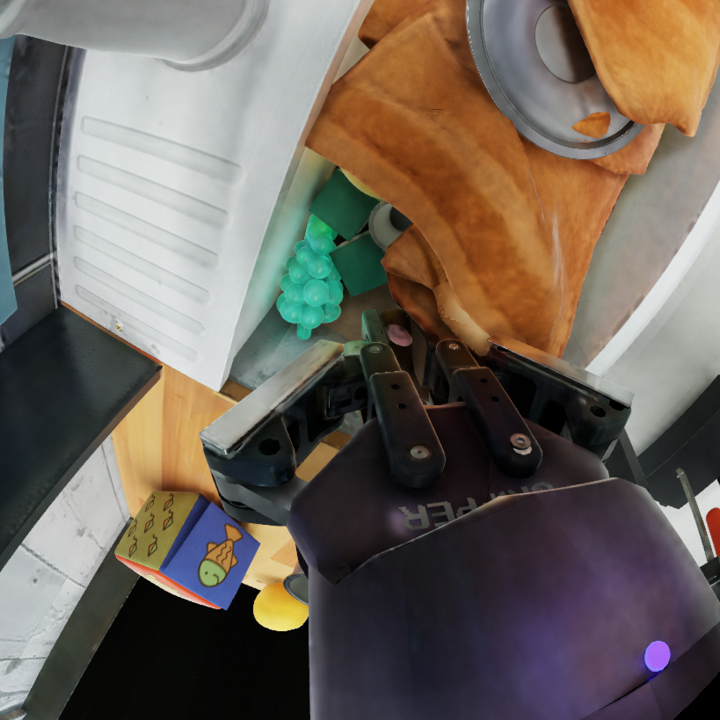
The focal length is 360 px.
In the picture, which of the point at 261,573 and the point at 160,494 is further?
the point at 261,573

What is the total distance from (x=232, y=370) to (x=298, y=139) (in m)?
0.130

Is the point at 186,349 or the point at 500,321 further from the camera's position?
the point at 186,349

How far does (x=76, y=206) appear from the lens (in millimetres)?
117

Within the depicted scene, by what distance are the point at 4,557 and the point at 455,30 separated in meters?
0.260

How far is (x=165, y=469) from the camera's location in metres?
0.242

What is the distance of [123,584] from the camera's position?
301 mm

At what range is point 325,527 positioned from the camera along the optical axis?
0.066 meters

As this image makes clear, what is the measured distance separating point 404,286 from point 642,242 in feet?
0.397

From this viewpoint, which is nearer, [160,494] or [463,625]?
[463,625]

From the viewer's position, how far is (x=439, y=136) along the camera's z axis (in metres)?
0.091

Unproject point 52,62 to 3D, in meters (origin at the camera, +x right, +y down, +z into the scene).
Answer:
(-0.119, -0.117, 0.065)

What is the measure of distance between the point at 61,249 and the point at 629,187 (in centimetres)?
30.8

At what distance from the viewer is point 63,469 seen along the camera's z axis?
107mm

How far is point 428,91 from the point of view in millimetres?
91

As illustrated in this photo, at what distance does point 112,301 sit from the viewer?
0.484 ft

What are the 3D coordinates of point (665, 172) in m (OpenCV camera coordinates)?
(0.154, -0.086, 0.112)
